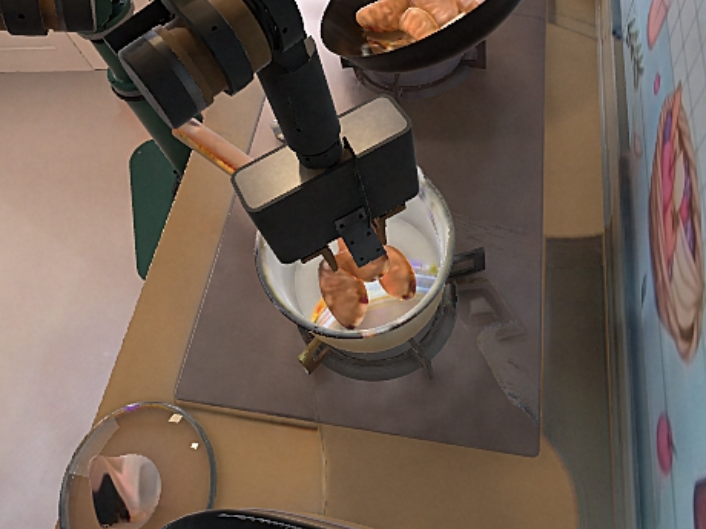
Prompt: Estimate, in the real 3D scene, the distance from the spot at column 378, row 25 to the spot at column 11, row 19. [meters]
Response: 0.464 metres.

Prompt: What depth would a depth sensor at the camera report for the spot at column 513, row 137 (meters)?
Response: 0.752 metres.

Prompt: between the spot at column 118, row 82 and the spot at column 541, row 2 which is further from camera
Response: The spot at column 118, row 82.

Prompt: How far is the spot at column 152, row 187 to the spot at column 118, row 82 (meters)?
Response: 0.482 metres.

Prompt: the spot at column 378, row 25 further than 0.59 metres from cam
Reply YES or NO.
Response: YES.

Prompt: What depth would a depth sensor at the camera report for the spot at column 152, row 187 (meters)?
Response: 1.592 metres.

